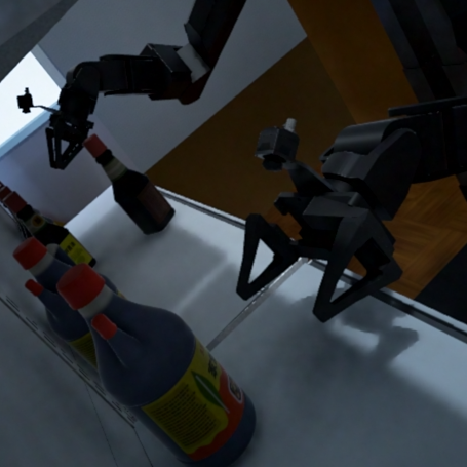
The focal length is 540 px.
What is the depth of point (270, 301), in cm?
63.4
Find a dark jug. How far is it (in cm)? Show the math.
Position in the image: (211, 434)
Edges: (129, 412), (200, 341)
Apparent size = √((200 - 129)² + (412 - 341)²) = 100 px
Actual size ≈ 8.1 cm
Depth = focal length · actual size / apparent size = 540 · 8.1 / 100 = 43.7 cm
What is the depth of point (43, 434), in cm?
34.6
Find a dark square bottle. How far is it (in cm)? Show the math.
Position in the image: (158, 212)
Edges: (100, 154), (165, 227)
Apparent size = √((165 - 100)² + (227 - 154)²) = 98 px
Actual size ≈ 17.5 cm
Depth = focal length · actual size / apparent size = 540 · 17.5 / 98 = 96.4 cm
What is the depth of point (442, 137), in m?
0.53
